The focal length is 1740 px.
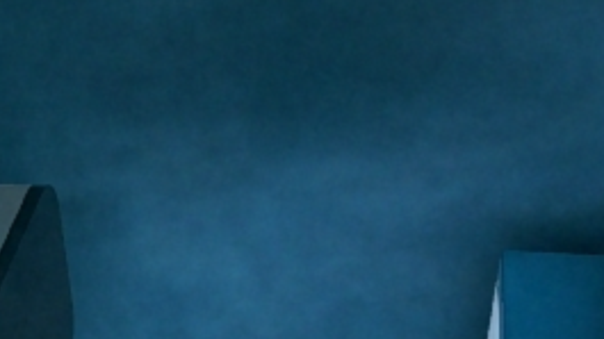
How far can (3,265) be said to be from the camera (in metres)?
0.17

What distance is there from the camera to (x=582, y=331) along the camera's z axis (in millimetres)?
190

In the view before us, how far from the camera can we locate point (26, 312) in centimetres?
17.4

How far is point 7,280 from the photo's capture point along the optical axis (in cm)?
16.7
